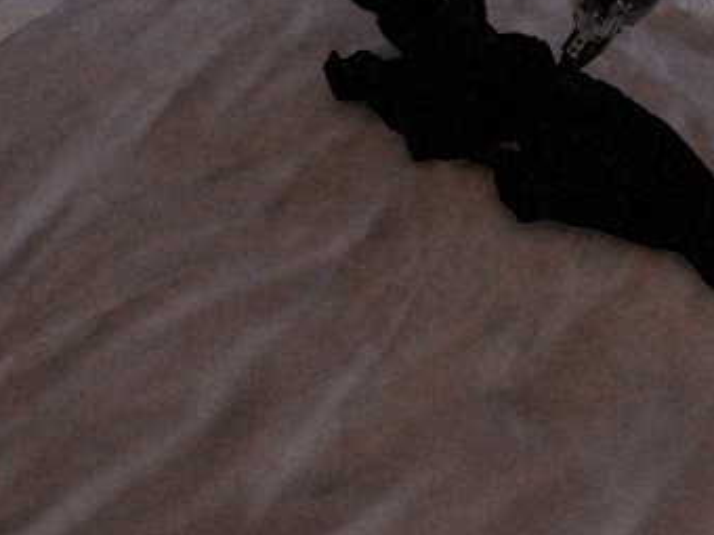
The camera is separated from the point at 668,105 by 36.8 in.
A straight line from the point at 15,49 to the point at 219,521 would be 25.7 in long.
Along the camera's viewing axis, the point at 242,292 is 33.8 in out.
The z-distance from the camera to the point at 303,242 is 35.0 in.
